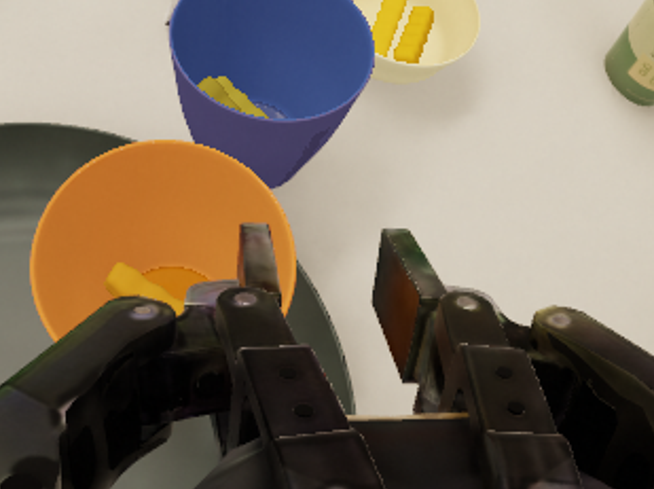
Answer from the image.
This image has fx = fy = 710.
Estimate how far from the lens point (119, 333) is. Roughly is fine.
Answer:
11 centimetres
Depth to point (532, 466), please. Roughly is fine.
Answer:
9 centimetres
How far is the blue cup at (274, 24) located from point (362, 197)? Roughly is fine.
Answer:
9 centimetres
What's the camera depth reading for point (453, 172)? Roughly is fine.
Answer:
34 centimetres
